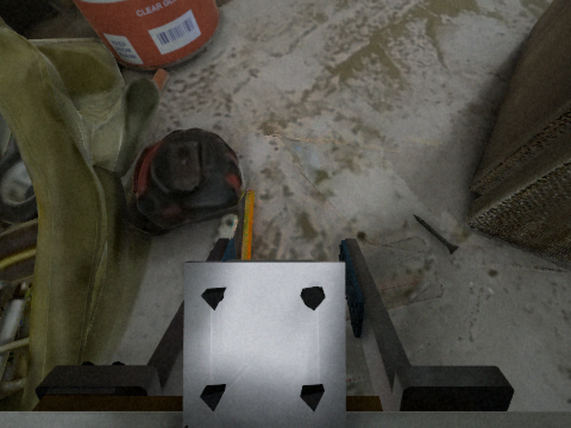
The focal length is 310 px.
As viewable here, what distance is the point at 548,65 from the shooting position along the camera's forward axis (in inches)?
7.48

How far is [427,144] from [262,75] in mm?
153

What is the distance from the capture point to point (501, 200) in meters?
0.180

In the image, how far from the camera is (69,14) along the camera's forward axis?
0.327 m

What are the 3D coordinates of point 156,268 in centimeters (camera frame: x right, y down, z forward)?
(-9.2, 3.9, 22.8)

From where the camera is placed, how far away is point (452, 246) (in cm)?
21.4

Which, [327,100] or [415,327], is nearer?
[415,327]

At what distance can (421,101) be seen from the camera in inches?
10.23

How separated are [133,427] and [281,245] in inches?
6.62

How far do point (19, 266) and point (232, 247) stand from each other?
121 mm

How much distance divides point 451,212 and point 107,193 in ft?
0.736

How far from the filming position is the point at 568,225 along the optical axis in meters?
0.171

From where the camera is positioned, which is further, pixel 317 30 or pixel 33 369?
pixel 317 30

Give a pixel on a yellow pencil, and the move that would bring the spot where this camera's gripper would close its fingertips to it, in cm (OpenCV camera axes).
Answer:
(249,214), offset (-2.7, -2.2, 5.8)

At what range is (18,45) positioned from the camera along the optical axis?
7.02 inches

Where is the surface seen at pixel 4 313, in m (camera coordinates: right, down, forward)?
(-0.171, 0.061, 0.197)

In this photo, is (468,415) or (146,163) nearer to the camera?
(468,415)

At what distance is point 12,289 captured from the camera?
0.224 m
